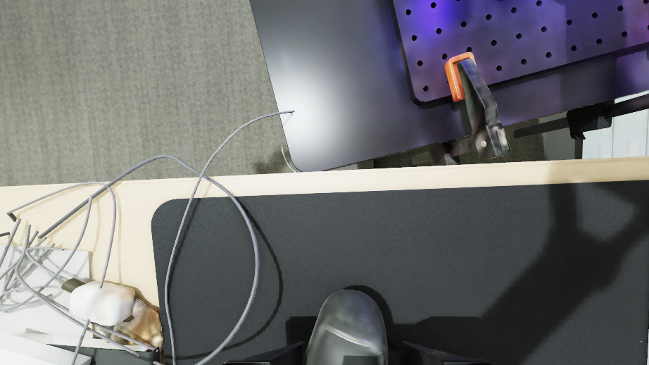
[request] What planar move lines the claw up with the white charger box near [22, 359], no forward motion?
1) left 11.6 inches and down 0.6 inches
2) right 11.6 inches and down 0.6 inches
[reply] 1
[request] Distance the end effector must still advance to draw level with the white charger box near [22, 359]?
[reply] 0.4 inches
